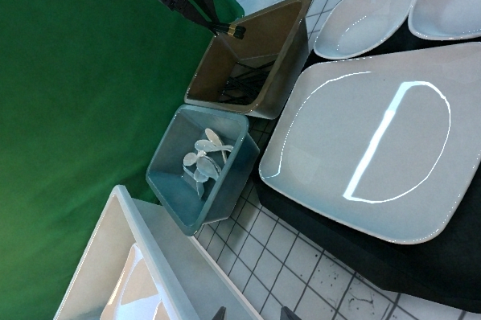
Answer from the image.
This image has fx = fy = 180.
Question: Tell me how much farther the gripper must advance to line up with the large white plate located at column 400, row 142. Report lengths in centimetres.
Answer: about 15.2 cm

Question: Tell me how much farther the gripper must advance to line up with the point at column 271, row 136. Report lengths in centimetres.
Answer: about 28.6 cm

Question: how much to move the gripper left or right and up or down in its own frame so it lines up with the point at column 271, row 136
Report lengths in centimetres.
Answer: 5.4 cm to the right, 4.1 cm up

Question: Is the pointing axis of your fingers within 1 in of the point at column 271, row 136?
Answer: no

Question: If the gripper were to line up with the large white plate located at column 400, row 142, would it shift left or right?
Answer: right

